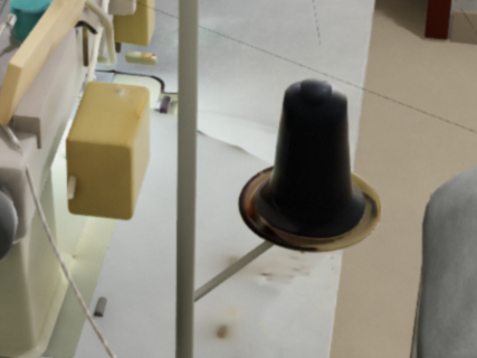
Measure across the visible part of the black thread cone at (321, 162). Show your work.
Real size: about 13.5 cm
Edges: (300, 237), (342, 90)
Apparent size = sqrt((342 - 300)^2 + (237 - 90)^2) = 153 px
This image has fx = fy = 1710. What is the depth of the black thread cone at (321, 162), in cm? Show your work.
Distance = focal length * real size / apparent size = 1710 * 13.5 / 153 = 150.9 cm
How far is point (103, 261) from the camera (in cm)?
172.8
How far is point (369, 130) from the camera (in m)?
3.28
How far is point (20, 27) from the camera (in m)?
1.66
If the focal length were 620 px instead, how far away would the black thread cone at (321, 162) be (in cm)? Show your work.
Distance = focal length * real size / apparent size = 620 * 13.5 / 153 = 54.7 cm
